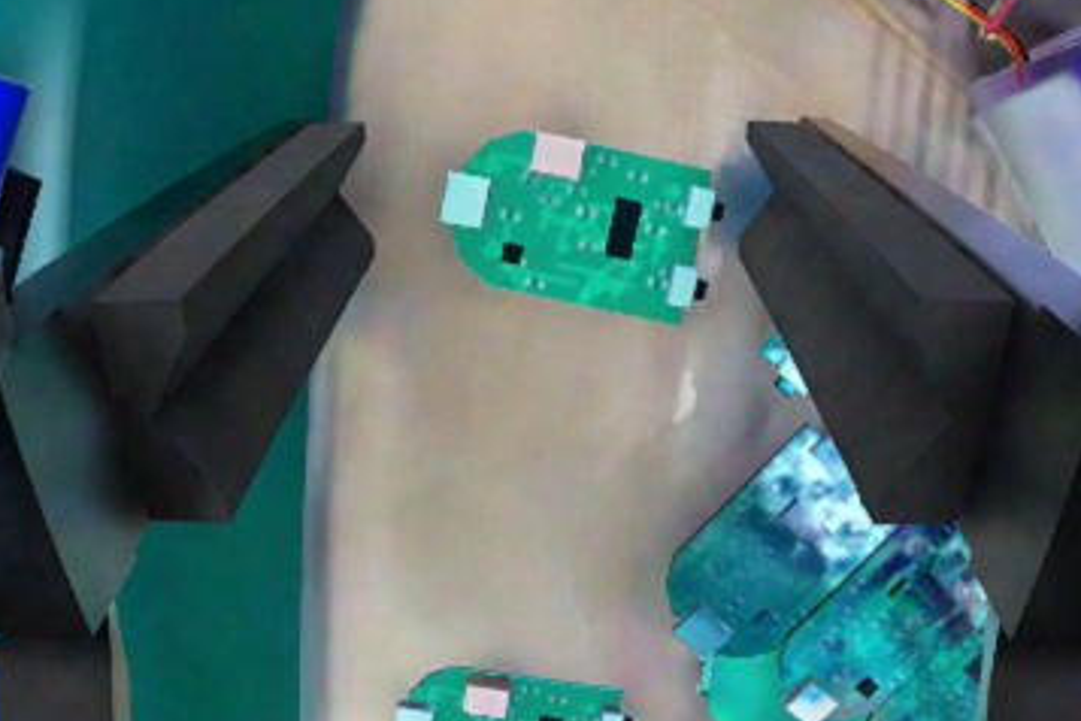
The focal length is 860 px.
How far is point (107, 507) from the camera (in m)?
0.058
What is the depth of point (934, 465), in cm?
6.1
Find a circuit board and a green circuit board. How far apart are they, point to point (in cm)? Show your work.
Circuit board: pixel (794, 543), depth: about 13.2 cm
Green circuit board: pixel (513, 213), depth: about 12.7 cm
Offset in the image plane: about 6.7 cm
Depth offset = 13.2 - 12.7 = 0.5 cm
Distance = sqrt(offset in the image plane^2 + depth offset^2) = sqrt(6.7^2 + 0.5^2) = 6.7 cm
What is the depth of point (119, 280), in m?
0.059
